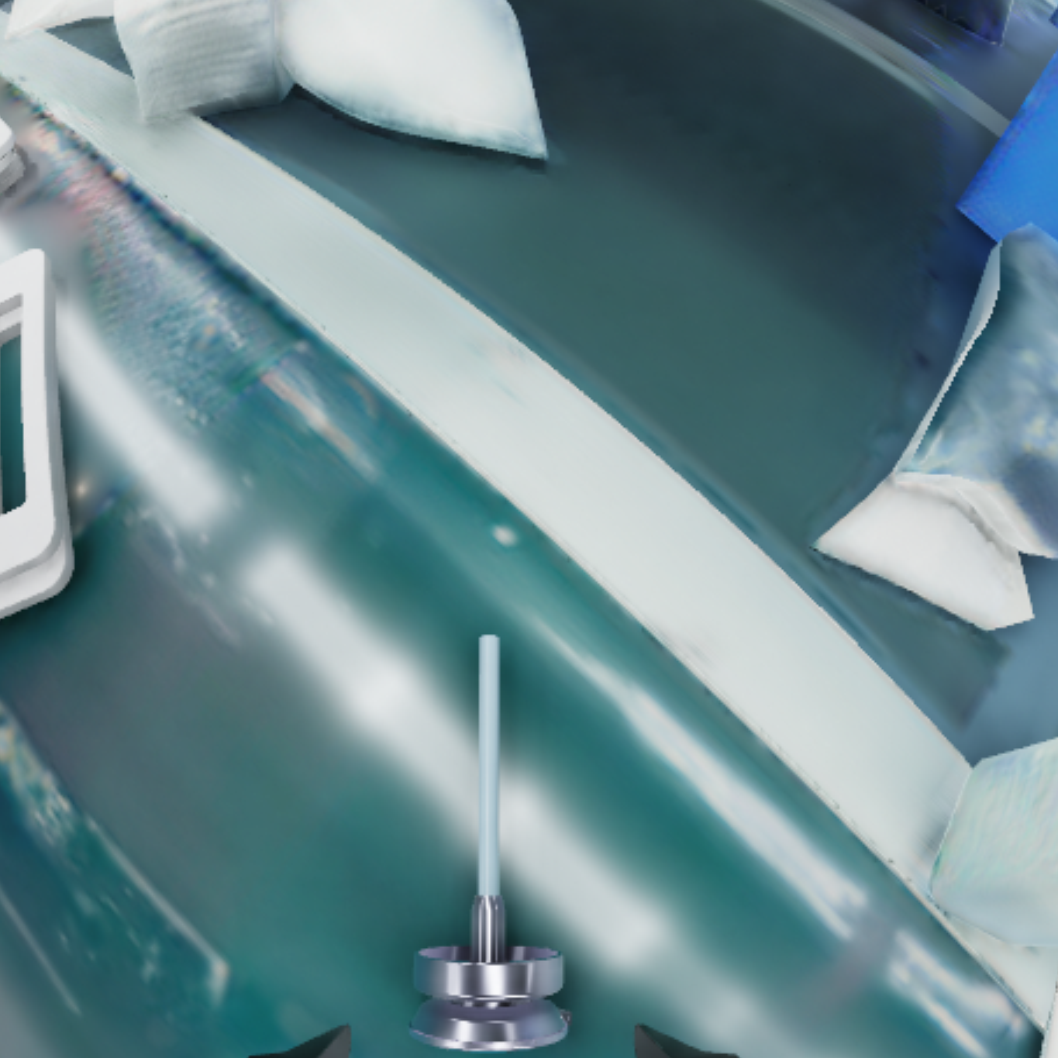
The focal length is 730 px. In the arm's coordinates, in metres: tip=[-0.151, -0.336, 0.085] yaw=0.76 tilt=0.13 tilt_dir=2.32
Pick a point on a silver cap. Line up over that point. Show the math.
Silver cap: at (496, 1019)
Spot straight below the gripper: (491, 1013)
Gap right in the image ≈ 0.001 m
Gap up in the image ≈ -0.001 m
Image right, in the arm's axes = (cos(yaw), sin(yaw)) = (cos(0.76), sin(0.76)) = (0.725, 0.689)
Image up, in the arm's axes = (-sin(yaw), cos(yaw)) = (-0.689, 0.725)
Move = gap right × image right + gap up × image up = 0.001 × (0.725, 0.689) + (-0.001) × (-0.689, 0.725) = (0.001, 0.000) m
New position = tip + move = (-0.151, -0.336) + (0.001, 0.000) = (-0.150, -0.336) m
Distance to move = √(0.001² + 0.000²) = 0.001 m
Lined up before the move (within 0.02 m)? 0.001 < 0.02, so yes
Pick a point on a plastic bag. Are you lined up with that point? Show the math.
Plastic bag: at (1005, 415)
Spot straight below the gripper: (491, 1013)
Gap right in the image ≈ 0.164 m
Gap up in the image ≈ 0.162 m
Image right, in the arm's axes = (cos(yaw), sin(yaw)) = (cos(0.76), sin(0.76)) = (0.725, 0.689)
Image up, in the arm's axes = (-sin(yaw), cos(yaw)) = (-0.689, 0.725)
Move = gap right × image right + gap up × image up = 0.164 × (0.725, 0.689) + 0.162 × (-0.689, 0.725) = (0.007, 0.230) m
New position = tip + move = (-0.151, -0.336) + (0.007, 0.230) = (-0.144, -0.106) m
Distance to move = √(0.007² + 0.230²) = 0.230 m
Lined up (within 0.02 m)? 0.230 ≥ 0.02, so no
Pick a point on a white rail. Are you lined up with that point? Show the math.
White rail: at (554, 447)
Spot straight below the gripper: (491, 1013)
Gap right in the image ≈ 0.021 m
Gap up in the image ≈ 0.165 m
Image right, in the arm's axes = (cos(yaw), sin(yaw)) = (cos(0.76), sin(0.76)) = (0.725, 0.689)
Image up, in the arm's axes = (-sin(yaw), cos(yaw)) = (-0.689, 0.725)
Move = gap right × image right + gap up × image up = 0.021 × (0.725, 0.689) + 0.165 × (-0.689, 0.725) = (-0.098, 0.134) m
New position = tip + move = (-0.151, -0.336) + (-0.098, 0.134) = (-0.249, -0.202) m
Distance to move = √((-0.098)² + 0.134²) = 0.166 m
Lined up (within 0.02 m)? 0.166 ≥ 0.02, so no
